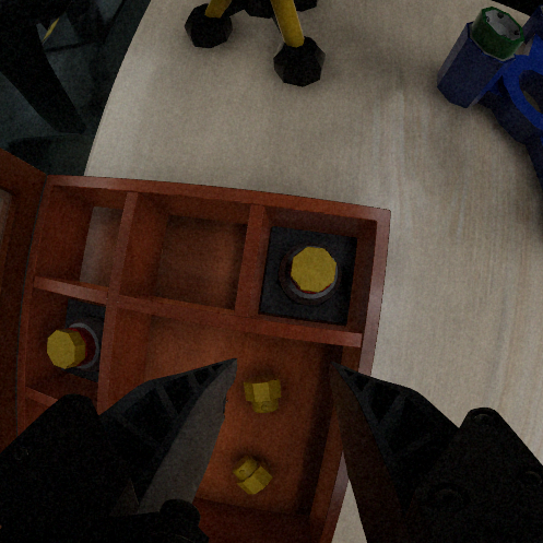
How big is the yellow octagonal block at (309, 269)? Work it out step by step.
Physical size: about 2.0 cm
Edges: (291, 267), (335, 272)
Size in the image = sqrt((335 - 291)^2 + (272 - 267)^2) = 44 px
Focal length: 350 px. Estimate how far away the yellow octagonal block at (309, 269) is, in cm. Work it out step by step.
Depth = focal length * physical size / size in the image = 350 * 2.0 / 44 = 15.9 cm
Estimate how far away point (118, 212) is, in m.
0.22
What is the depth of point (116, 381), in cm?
16.4
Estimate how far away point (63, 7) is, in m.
0.19
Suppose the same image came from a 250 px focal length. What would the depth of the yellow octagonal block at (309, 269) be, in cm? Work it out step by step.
Depth = focal length * physical size / size in the image = 250 * 2.0 / 44 = 11.4 cm
